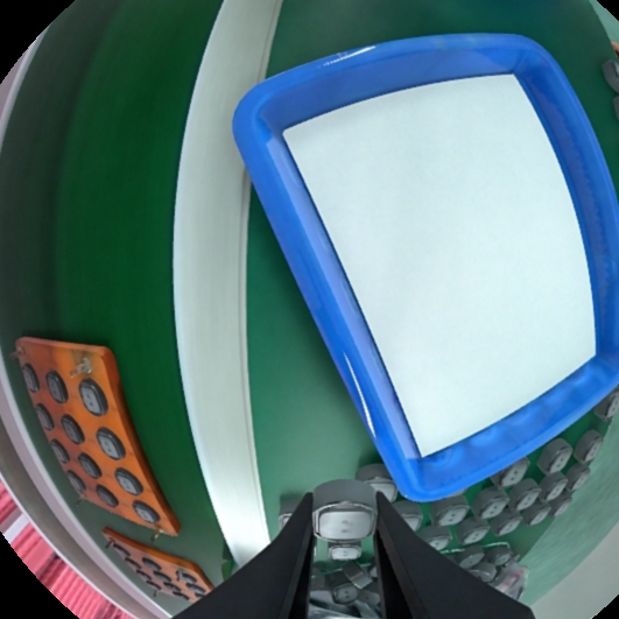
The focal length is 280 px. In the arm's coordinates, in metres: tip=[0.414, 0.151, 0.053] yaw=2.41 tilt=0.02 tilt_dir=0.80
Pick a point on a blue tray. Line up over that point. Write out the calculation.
Blue tray: pixel (402, 61)
Spot straight below the gripper: (341, 433)
Offset right in the picture ~ 0.025 m
Offset up in the picture ~ 0.179 m
Picture right, in the arm's axes = (cos(yaw), sin(yaw)) = (cos(2.41), sin(2.41)) = (-0.744, 0.668)
Picture up, in the arm's axes = (-sin(yaw), cos(yaw)) = (-0.668, -0.744)
Move = offset right * picture right + offset up * picture up = 0.025 * (-0.744, 0.668) + 0.179 * (-0.668, -0.744) = (-0.138, -0.116) m
Goal = tip + move = (0.414, 0.151) + (-0.138, -0.116) = (0.276, 0.035) m
Distance to move = sqrt((-0.138)**2 + (-0.116)**2) = 0.180 m
Lined up before moving (within 0.02 m)? 0.180 >= 0.02, so no
